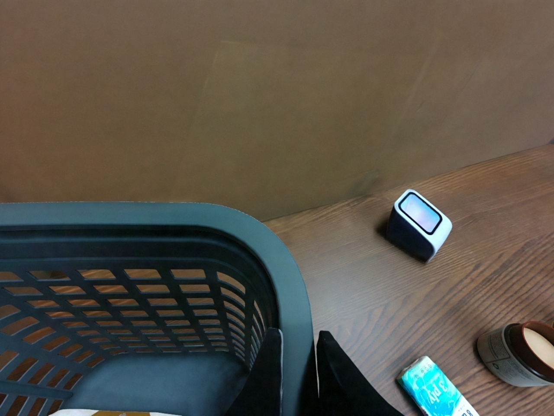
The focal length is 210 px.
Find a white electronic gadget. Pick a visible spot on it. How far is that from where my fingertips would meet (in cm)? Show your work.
Where the fingertips would meet: at (297, 342), depth ~ 8.7 cm
White electronic gadget: at (431, 225), depth ~ 42.4 cm
Forward = object depth - fingertip depth = 42.4 - 8.7 = 33.7 cm
Right of the fingertips ~ 29.9 cm
Down from the fingertips ~ -1.9 cm
Total distance = sqrt(forward**2 + right**2 + down**2) = sqrt(33.7**2 + 29.9**2 + (-1.9)**2) = 45.1 cm
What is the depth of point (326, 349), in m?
0.073
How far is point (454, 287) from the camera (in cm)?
39.9
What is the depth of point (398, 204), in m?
0.422
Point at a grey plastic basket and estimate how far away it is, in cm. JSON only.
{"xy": [110, 230], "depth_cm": 14.5}
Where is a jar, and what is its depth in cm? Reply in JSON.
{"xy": [529, 348], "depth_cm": 26.2}
